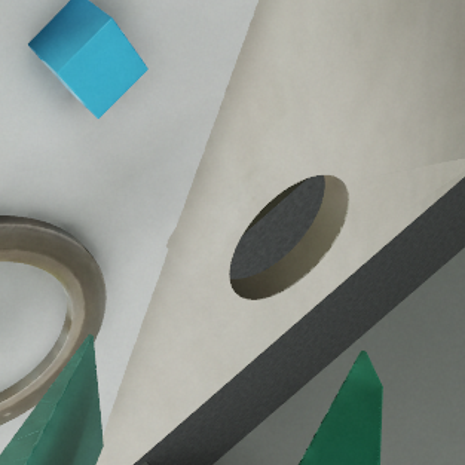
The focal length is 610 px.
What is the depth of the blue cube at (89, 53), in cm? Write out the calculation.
Real span ~ 2.7 cm
Edge pixels: (53, 17), (126, 90)
Span in pixels = sqrt((126 - 53)**2 + (90 - 17)**2) = 103 px
Depth = focal length * real span / span in pixels = 610 * 2.7 / 103 = 16.0 cm
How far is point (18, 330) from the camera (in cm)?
23.9
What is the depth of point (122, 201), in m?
0.23
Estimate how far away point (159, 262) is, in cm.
25.9
